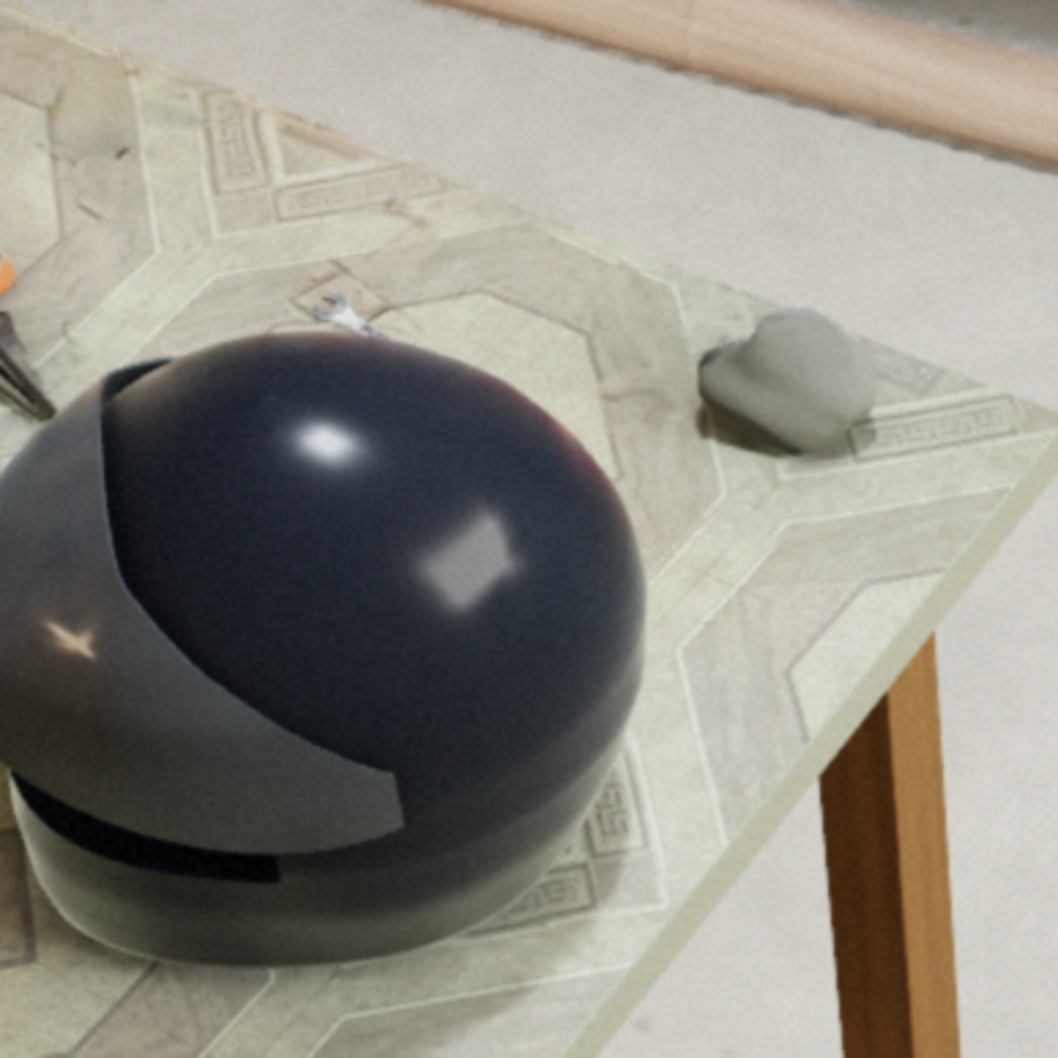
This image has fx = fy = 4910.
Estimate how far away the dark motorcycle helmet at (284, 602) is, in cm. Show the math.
Real size ≈ 28.7 cm
Opposite edges: (221, 341), (371, 960)
Apparent size = sqrt((371 - 221)^2 + (960 - 341)^2) = 637 px
Distance = focal length * real size / apparent size = 4910 * 28.7 / 637 = 221.2 cm
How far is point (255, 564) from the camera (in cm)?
202.6
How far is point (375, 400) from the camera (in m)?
2.056
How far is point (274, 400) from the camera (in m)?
2.049
